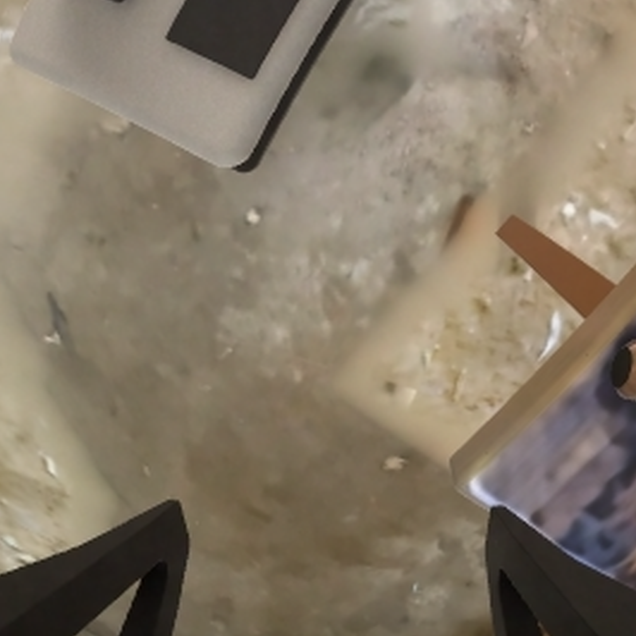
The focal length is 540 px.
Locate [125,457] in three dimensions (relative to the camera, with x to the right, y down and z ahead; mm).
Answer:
(-456, 322, 1185)

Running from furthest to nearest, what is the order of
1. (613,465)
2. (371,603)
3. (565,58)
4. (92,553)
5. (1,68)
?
(371,603)
(1,68)
(565,58)
(613,465)
(92,553)

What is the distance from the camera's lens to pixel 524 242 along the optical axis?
30.63 inches

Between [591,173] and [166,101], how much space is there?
0.73 m

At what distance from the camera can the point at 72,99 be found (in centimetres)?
92.0

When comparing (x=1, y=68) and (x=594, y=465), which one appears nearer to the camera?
(x=594, y=465)

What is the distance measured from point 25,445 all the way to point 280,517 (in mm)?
677

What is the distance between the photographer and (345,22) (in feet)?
2.73

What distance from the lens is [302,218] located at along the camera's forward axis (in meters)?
0.96

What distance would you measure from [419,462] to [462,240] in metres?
0.48

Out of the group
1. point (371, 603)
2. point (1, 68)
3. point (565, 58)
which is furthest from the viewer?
point (371, 603)

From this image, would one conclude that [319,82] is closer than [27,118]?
Yes

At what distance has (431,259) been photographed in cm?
96.0

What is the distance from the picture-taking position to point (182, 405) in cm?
111.8

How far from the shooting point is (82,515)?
1.27 m

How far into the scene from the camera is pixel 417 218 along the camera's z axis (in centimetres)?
93.9

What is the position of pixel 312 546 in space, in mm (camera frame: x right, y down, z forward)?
(-23, 549, 1221)

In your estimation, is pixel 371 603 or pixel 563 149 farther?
pixel 371 603

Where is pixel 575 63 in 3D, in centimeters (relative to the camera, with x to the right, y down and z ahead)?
(44.5, -46.0, 80.8)

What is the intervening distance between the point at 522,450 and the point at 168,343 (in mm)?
932

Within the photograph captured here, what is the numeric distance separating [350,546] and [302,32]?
108.6cm

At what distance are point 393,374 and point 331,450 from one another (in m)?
0.22

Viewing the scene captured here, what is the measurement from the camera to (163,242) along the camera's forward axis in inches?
39.41
